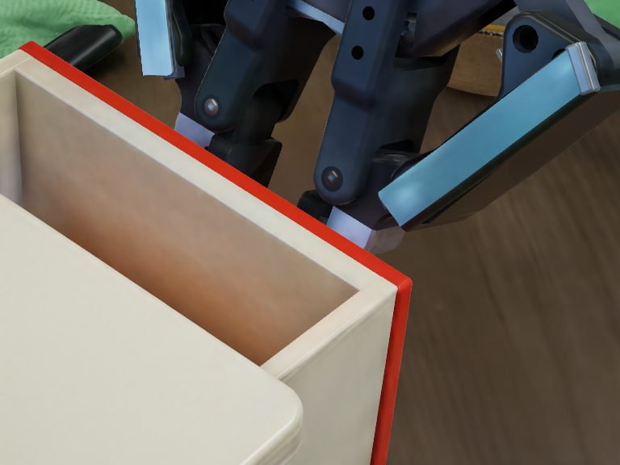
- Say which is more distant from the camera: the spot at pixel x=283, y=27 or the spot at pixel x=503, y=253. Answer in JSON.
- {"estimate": "spot at pixel x=503, y=253"}
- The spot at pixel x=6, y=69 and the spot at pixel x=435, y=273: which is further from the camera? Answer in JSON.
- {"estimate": "spot at pixel x=435, y=273"}
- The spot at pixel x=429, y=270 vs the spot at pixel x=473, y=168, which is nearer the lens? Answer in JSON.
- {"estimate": "spot at pixel x=473, y=168"}
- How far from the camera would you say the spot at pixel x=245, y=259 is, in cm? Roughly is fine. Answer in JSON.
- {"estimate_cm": 39}
